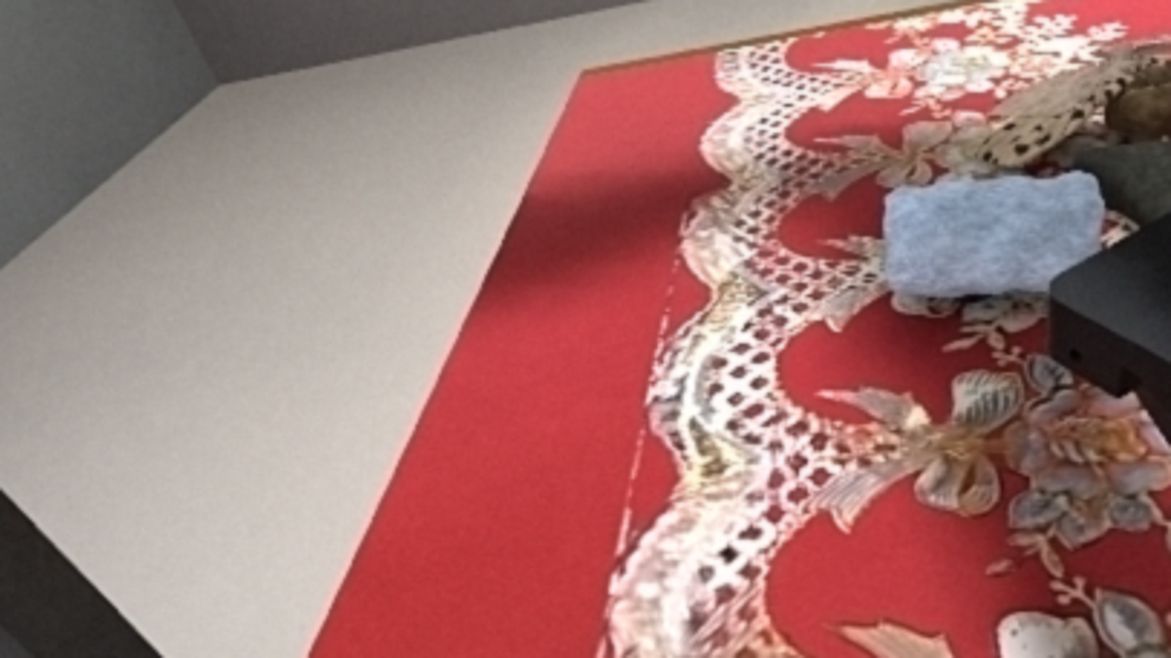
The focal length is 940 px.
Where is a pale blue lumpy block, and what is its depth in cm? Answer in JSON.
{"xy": [1016, 217], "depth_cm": 34.1}
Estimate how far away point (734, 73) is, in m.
0.613
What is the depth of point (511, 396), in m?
0.391
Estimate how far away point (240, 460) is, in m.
1.815
